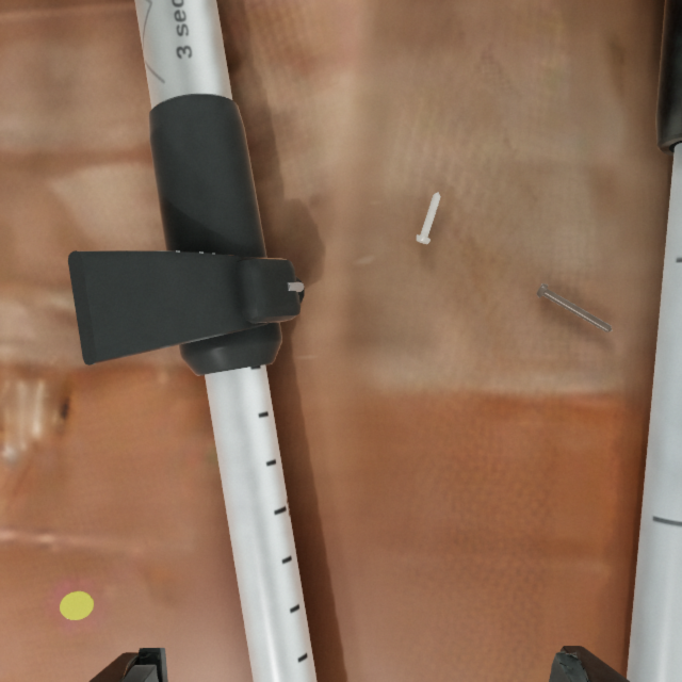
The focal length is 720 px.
**The small screw at pixel column 594, row 320 to the point at column 245, row 404, how far? Report lengths in mm. Just the number.**
82

**Measure the point at column 275, row 268 to the silver trekking pole at pixel column 210, row 233, straight line. Report lengths in mm. Just the number.**
16

**From the camera's point of view, is the point at column 137, row 255 or the small screw at pixel column 594, row 320 farther away?**
small screw at pixel column 594, row 320

**Say the depth of the silver trekking pole at pixel column 210, row 233. Report lengths in mm. Just the number.**
155

